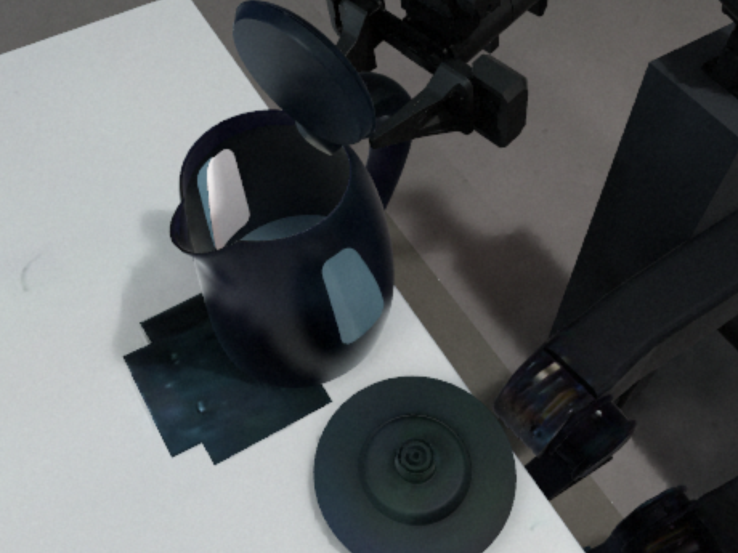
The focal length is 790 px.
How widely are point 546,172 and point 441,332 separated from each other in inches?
18.90

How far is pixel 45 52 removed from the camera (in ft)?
2.875

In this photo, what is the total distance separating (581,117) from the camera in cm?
184.3

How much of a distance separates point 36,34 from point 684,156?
1745mm

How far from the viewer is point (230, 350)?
2.068 feet

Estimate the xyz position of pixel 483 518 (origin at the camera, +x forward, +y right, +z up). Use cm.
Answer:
(57.6, 8.3, -17.4)

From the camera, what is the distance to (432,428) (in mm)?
602

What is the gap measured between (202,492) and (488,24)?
1.352 ft

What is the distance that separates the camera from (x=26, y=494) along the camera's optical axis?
606 millimetres

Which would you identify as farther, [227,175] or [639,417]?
[639,417]

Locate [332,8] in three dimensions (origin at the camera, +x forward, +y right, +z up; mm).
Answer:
(615, -29, 213)

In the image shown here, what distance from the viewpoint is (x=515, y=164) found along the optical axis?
1767 mm

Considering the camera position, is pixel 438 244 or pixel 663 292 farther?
pixel 438 244

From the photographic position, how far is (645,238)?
1016mm

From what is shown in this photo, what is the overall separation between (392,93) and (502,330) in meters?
1.031

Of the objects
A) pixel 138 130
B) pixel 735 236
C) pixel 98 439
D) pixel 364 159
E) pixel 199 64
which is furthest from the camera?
pixel 364 159

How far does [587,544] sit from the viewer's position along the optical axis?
1319 mm
